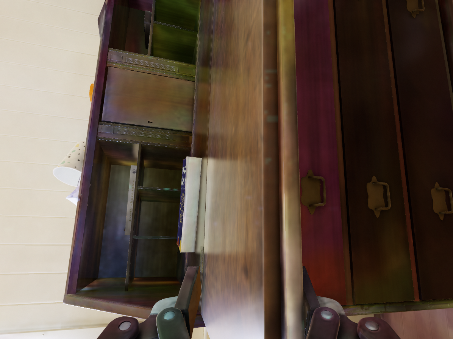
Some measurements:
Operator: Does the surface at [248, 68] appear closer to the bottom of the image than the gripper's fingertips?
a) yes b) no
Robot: b) no
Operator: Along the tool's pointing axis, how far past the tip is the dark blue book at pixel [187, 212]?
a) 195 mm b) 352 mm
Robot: b) 352 mm
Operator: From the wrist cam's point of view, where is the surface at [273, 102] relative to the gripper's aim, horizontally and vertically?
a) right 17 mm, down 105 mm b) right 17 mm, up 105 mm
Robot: b) right 17 mm, up 105 mm
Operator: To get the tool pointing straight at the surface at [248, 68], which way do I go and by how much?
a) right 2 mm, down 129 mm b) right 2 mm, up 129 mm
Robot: b) right 2 mm, up 129 mm
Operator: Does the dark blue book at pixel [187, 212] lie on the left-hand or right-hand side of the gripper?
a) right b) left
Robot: b) left
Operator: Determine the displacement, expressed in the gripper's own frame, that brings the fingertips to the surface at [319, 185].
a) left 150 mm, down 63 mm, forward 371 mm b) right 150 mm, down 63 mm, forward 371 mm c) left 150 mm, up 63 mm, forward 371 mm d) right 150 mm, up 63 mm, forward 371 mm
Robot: b) right 150 mm, down 63 mm, forward 371 mm
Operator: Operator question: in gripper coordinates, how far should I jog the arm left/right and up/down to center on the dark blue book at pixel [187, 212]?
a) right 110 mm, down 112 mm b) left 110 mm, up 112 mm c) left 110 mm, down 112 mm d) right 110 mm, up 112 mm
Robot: c) left 110 mm, down 112 mm
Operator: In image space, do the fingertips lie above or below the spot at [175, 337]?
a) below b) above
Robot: b) above
